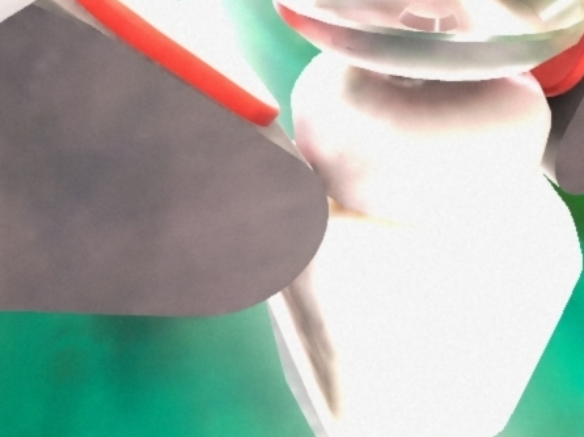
Query: Find the depth of the point at [267, 64]. Answer in cm. Just the number.
Result: 42
Query: Of the point at [274, 255] and the point at [83, 376], which sits deeper in the scene?
Result: point at [83, 376]
Query: Please tell me the depth of the point at [165, 298] as seen from the camera. Answer in cm. Just the number.
Result: 6
Query: Measure the straight-line distance from the point at [274, 255] to the point at [487, 372]. Answer in cm. Just the number.
Result: 5
Query: Range to the point at [481, 331]? Answer in cm. Just the number.
Result: 7
Query: Give the 3D distance separating the point at [83, 376] and the point at [481, 331]. Answer in cm. Just the number.
Result: 20
Query: what depth is the point at [487, 372] at
Answer in cm. Just the number.
Result: 9
Query: I want to know how far the point at [207, 423] is from the camera. Answer in cm. Just the number.
Result: 20
